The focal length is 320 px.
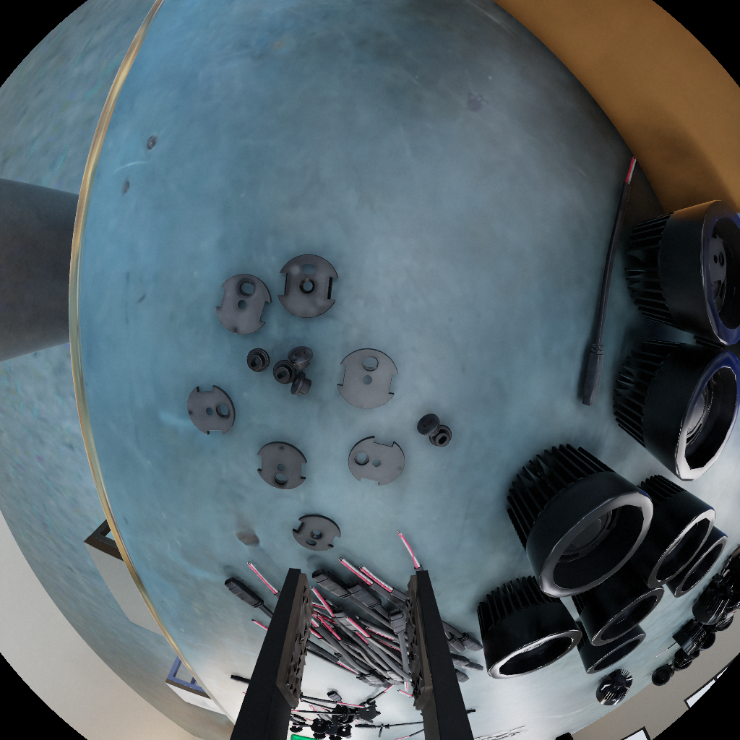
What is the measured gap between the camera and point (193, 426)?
0.134 metres

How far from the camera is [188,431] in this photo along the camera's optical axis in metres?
0.135

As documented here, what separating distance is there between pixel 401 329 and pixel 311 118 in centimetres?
9.8

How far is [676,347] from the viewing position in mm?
97

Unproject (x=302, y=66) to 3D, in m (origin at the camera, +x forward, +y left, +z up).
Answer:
(0.095, 0.030, 0.135)

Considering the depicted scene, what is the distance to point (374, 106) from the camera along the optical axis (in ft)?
0.331

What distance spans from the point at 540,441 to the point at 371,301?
0.102 metres

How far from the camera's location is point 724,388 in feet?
0.276

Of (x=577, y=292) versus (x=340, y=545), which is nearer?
(x=577, y=292)

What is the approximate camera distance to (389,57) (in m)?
0.094

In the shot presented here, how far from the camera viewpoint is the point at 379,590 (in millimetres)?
154

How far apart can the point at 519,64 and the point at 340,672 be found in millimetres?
434

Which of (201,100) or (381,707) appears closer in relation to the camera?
(201,100)

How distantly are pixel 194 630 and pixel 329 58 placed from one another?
0.397 m

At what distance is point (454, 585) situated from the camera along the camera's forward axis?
15.8 cm

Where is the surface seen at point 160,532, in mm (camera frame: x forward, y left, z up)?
(153, 131, -102)
